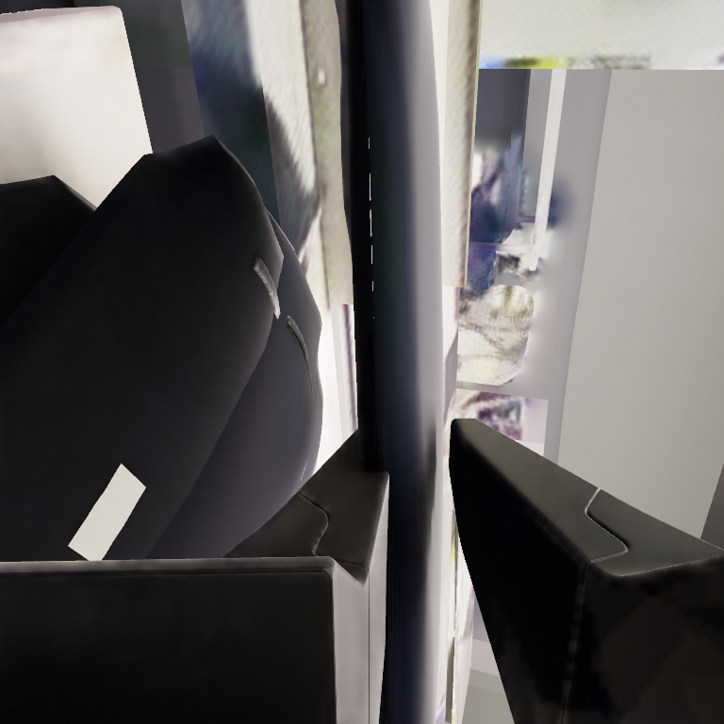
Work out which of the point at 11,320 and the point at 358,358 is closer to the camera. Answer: The point at 358,358.
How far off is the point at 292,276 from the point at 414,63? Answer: Approx. 10.7 inches.
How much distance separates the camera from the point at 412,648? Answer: Approx. 3.7 inches.
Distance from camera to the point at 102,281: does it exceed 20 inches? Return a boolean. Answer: False
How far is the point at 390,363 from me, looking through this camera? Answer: Approx. 3.2 inches.
